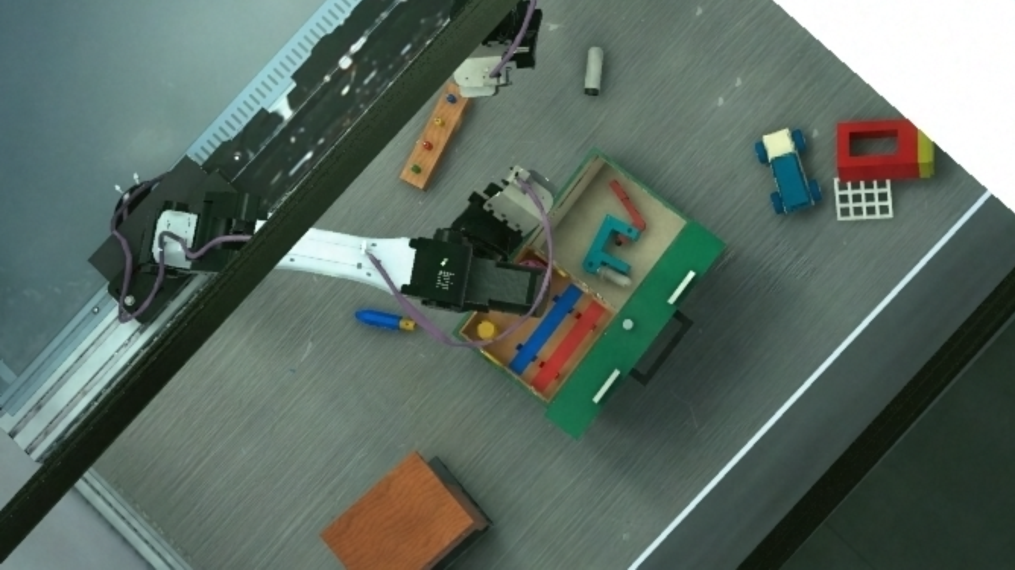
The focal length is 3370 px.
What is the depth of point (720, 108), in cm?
407.8
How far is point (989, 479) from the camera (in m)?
4.71
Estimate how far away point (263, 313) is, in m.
4.14
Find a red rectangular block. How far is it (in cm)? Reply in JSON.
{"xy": [910, 154], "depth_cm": 397.8}
